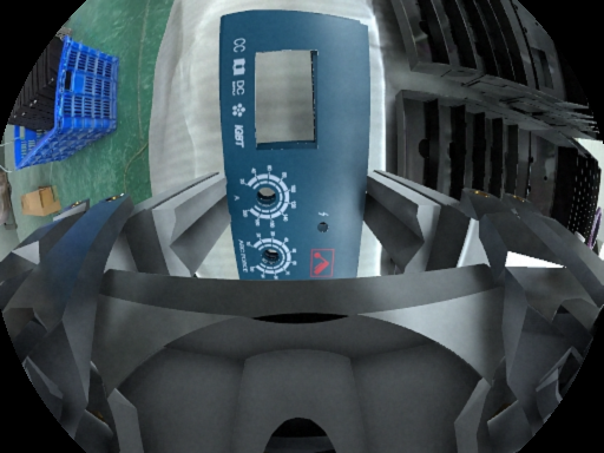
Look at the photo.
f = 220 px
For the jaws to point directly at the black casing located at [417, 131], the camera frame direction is up.
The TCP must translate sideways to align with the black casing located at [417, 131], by 85 mm right.
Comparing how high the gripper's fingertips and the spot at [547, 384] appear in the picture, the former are higher.
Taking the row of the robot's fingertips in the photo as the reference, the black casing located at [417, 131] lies above it.
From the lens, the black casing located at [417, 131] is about 127 mm away.
